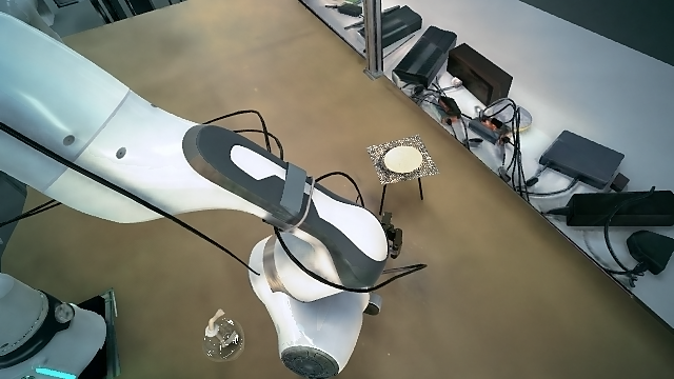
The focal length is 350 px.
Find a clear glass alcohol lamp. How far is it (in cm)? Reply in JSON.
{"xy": [231, 336], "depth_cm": 62.5}
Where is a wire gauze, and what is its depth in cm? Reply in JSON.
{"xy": [405, 157], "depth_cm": 76.2}
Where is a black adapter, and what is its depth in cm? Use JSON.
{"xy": [656, 252], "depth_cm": 68.2}
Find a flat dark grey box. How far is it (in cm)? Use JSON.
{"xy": [602, 164], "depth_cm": 83.2}
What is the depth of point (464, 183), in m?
0.866
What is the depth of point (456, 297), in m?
0.688
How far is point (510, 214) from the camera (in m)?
0.795
